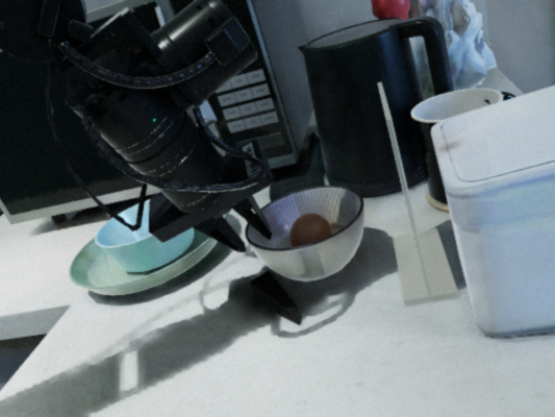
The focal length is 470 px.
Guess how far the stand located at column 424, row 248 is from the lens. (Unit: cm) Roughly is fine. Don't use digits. forty-four centimetres
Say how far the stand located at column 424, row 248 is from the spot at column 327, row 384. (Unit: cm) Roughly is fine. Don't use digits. seventeen centimetres
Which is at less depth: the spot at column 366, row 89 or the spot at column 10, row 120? the spot at column 366, row 89
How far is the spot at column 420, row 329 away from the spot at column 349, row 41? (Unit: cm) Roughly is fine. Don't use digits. thirty-one centimetres
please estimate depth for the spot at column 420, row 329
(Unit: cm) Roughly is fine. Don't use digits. thirty-six centimetres
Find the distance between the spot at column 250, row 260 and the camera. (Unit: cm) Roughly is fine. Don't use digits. fifty-three centimetres
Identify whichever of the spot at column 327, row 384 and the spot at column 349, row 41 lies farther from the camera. the spot at column 349, row 41
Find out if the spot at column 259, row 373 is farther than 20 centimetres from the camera yes
